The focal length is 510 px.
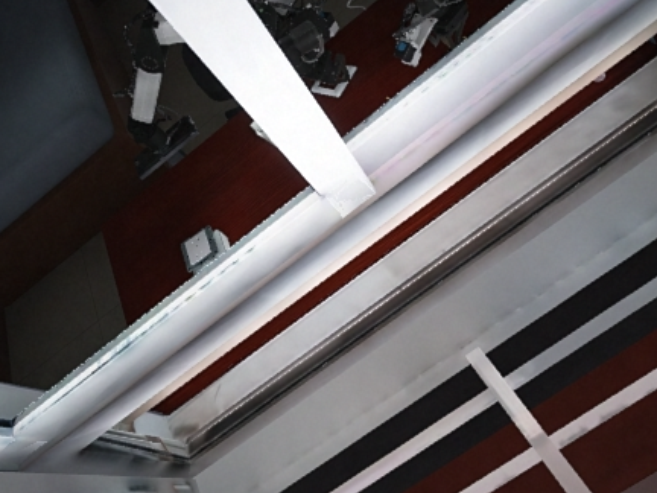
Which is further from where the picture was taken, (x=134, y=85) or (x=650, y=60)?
(x=134, y=85)

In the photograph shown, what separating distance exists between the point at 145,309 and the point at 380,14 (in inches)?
36.18

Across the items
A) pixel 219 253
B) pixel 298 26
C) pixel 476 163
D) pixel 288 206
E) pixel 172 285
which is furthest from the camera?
pixel 172 285

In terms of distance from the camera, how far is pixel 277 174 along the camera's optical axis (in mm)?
1185

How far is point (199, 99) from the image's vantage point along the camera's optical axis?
105.50 inches

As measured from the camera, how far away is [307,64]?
1119 mm

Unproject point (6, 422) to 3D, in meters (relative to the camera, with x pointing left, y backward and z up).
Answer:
(0.389, -0.590, -0.212)

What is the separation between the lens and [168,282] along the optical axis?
46.54 inches

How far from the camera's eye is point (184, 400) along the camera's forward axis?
102.9cm

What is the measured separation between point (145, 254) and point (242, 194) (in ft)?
0.981

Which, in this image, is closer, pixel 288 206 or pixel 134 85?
pixel 288 206

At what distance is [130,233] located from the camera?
131.3 centimetres

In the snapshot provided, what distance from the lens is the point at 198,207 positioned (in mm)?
1247

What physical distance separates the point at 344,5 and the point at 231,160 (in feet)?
5.271

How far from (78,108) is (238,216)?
4.595 ft

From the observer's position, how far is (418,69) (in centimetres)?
114.4

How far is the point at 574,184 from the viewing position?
840 millimetres

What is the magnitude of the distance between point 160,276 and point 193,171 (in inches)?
11.62

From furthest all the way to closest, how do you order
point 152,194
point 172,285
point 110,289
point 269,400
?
point 110,289 > point 152,194 > point 172,285 > point 269,400

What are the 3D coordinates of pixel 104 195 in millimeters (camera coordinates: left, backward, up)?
(1093, -2411, 248)

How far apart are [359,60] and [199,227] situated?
1.828 ft

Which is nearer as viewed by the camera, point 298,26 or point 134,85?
point 298,26

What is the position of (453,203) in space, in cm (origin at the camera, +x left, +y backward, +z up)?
(-23.3, -96.9, 8.1)
